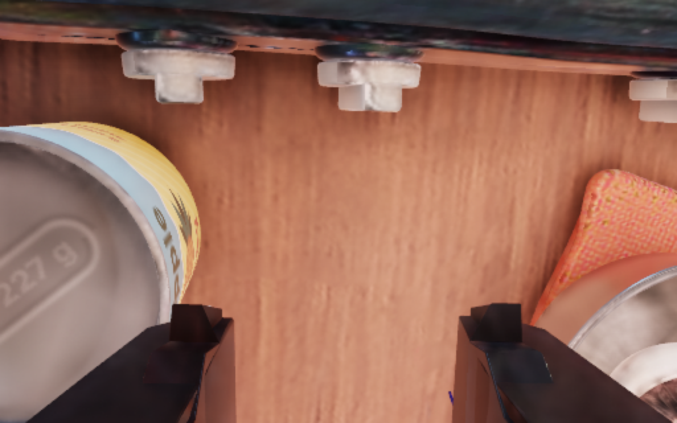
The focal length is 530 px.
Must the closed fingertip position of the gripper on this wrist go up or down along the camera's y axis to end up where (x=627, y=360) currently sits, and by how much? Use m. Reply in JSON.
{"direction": "down", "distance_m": 0.020}

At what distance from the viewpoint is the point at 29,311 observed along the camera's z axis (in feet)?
0.36

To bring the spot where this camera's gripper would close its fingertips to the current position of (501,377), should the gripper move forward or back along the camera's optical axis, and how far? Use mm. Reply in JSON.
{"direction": "back", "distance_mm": 22}

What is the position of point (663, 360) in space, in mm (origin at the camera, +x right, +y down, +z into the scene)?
(95, 43, 154)

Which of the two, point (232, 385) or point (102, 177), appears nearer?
point (232, 385)

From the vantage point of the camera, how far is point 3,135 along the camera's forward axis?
97 millimetres

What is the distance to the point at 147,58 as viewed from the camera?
0.12 metres

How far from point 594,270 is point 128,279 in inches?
5.41

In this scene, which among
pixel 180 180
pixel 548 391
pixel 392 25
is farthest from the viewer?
pixel 180 180

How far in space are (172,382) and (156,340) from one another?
1.2cm

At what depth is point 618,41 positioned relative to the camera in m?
0.13

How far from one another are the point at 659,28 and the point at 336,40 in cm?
7.6

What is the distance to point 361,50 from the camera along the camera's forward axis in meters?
0.12

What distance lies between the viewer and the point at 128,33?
117 mm

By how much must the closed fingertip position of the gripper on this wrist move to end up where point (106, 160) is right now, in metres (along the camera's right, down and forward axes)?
(-0.049, -0.037, 0.028)

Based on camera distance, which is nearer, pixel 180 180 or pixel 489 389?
pixel 489 389

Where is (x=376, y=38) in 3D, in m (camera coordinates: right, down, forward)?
(0.009, -0.040, 0.122)

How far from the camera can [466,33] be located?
0.12 metres

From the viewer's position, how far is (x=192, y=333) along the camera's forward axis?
0.07m

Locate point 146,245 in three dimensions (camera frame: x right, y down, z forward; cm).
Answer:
(-4.1, 0.7, 11.1)

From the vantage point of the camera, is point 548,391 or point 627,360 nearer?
point 548,391

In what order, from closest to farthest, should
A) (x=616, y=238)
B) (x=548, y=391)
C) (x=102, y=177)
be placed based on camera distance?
1. (x=548, y=391)
2. (x=102, y=177)
3. (x=616, y=238)

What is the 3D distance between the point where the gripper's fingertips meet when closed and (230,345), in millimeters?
19

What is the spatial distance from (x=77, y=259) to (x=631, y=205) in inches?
6.33

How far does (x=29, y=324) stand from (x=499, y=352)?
9.8 cm

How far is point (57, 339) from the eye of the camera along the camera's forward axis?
113mm

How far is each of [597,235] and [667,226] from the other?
24mm
